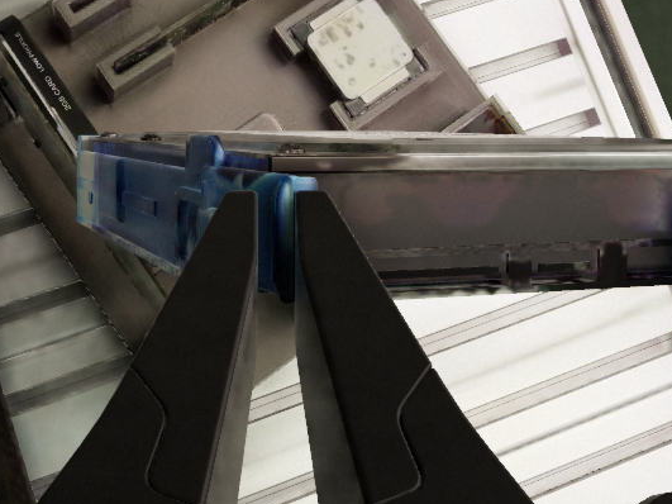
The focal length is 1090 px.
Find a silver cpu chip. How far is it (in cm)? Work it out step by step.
Pixel: (385, 60)
Opposite edges: (327, 7), (388, 93)
Size in the image = √((388 - 327)² + (93 - 7)²) = 105 px
True size ≈ 5.2 cm
Distance from the camera = focal length × true size / size in the image = 1090 × 5.2 / 105 = 54.0 cm
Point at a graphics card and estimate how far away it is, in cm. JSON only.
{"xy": [56, 118], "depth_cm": 44.3}
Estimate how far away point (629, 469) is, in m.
0.532
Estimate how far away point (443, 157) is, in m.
0.159
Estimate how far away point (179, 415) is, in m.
0.106
